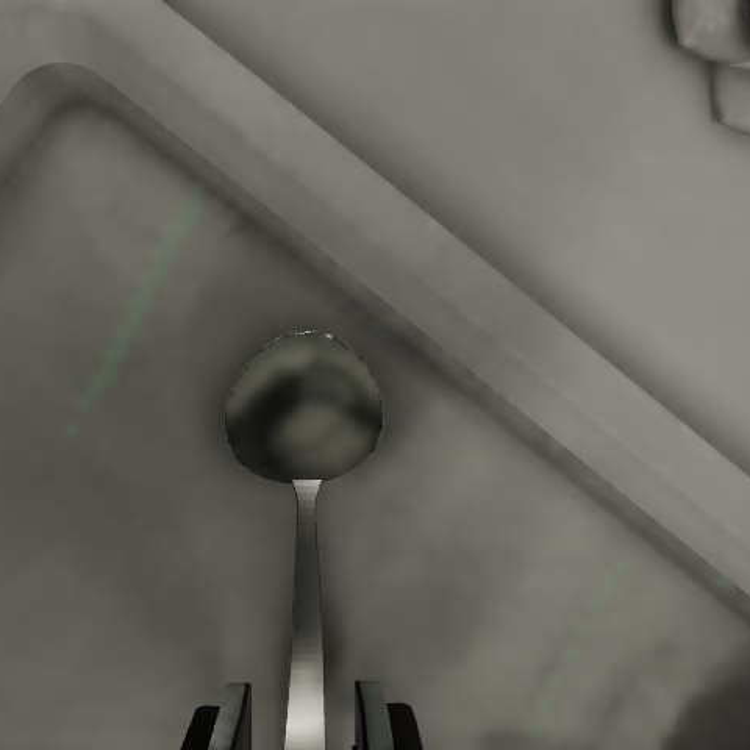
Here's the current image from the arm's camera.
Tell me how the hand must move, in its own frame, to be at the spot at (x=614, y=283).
83 mm to the right, 107 mm up, 22 mm forward
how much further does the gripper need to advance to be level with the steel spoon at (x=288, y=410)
5 mm
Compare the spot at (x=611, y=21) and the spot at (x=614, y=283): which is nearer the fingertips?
the spot at (x=614, y=283)
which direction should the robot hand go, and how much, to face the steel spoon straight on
4 mm to the left, 75 mm up
